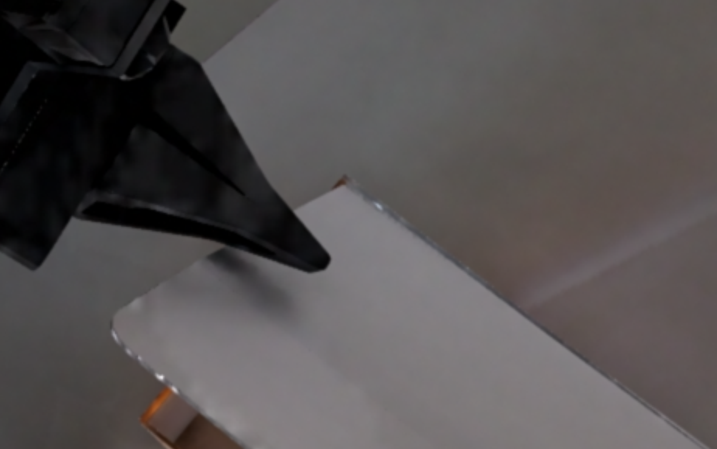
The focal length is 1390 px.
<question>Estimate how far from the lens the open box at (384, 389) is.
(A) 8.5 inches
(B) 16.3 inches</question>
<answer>B</answer>
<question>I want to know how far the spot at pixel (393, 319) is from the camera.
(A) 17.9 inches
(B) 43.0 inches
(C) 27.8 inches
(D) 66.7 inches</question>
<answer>A</answer>
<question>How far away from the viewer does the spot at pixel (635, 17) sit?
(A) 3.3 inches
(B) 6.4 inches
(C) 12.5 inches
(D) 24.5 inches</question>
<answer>D</answer>
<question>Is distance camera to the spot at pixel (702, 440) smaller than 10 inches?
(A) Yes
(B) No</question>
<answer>B</answer>
